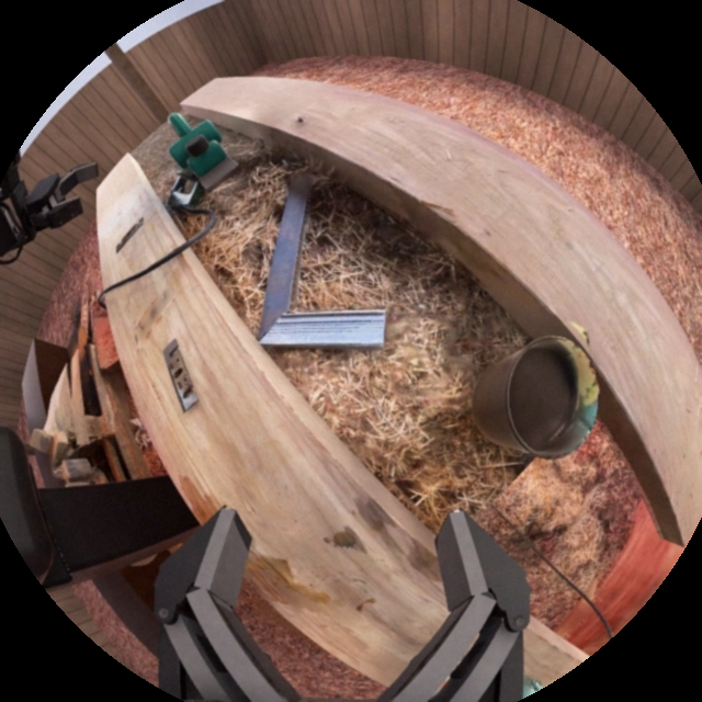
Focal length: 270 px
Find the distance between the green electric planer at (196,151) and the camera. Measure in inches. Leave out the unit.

14

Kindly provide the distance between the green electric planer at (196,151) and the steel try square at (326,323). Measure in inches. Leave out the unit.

18

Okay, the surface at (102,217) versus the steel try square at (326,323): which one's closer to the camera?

steel try square at (326,323)

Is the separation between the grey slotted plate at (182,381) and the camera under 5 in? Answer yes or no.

no

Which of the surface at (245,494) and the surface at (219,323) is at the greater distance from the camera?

surface at (219,323)

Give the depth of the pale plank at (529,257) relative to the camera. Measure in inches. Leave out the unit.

8

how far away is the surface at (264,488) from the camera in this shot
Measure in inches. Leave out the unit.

8

